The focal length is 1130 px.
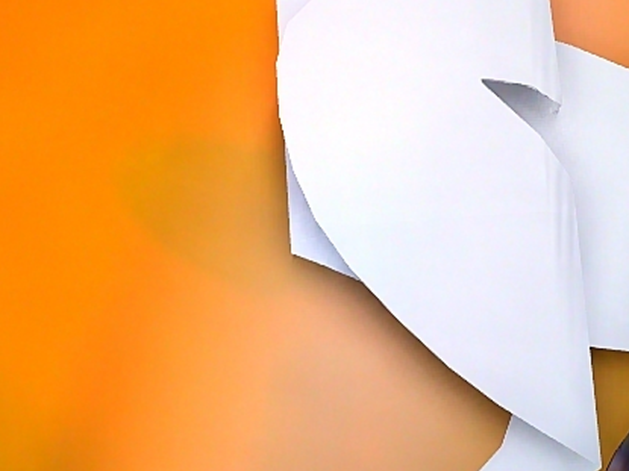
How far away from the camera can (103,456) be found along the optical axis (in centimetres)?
16.6

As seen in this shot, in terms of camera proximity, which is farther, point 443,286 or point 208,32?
point 208,32

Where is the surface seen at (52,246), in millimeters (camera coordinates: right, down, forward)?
(-40, 2, 174)

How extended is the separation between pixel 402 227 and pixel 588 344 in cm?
3.2

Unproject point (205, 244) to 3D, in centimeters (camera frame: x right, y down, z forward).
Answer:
(-1.7, 0.1, 17.3)

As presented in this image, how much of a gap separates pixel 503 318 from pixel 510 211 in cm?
1.5

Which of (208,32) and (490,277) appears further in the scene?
(208,32)

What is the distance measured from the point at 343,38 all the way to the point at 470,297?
4.3 cm

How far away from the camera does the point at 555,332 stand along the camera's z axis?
16.0 centimetres

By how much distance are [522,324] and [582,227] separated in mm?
19

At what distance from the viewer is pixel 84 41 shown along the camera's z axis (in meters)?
0.182

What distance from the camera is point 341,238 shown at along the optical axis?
0.162 metres

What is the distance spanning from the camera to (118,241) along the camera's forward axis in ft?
0.570

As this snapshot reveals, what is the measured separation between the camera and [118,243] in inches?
6.84

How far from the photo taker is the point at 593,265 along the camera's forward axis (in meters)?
0.166

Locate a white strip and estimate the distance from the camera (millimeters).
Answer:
[388,91], 165 millimeters

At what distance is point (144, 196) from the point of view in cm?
17.5
